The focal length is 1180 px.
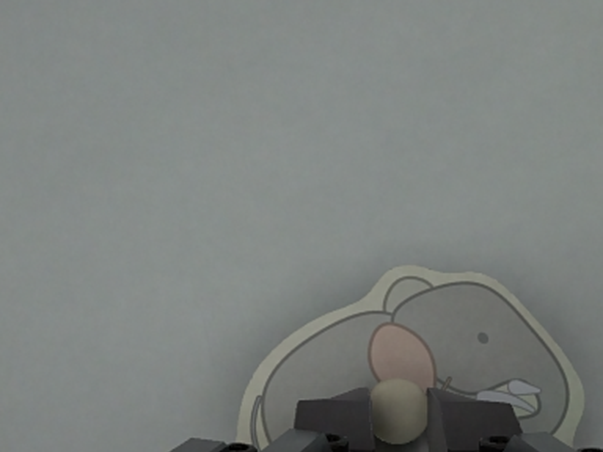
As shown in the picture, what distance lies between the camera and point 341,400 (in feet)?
0.653

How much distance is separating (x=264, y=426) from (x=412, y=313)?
0.038 metres

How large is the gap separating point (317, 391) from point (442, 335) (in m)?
0.028

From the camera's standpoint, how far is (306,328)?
0.242 meters

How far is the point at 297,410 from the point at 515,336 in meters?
0.064

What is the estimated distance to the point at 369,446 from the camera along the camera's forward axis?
17.5cm

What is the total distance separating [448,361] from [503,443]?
72mm

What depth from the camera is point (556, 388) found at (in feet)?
0.771

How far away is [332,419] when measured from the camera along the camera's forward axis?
18.8 centimetres

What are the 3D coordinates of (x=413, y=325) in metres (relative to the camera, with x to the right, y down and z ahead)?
(0.023, 0.021, 0.241)

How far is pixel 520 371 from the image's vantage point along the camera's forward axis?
23.7 centimetres

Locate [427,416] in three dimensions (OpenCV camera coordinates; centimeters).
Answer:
(2.4, 3.7, 22.5)

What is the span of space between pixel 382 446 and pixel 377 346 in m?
0.021

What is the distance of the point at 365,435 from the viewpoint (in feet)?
0.591

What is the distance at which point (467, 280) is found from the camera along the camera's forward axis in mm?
244

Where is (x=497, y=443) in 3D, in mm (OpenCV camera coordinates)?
(28, 31, 166)

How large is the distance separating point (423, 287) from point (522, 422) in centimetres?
3.4

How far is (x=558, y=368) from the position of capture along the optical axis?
237mm
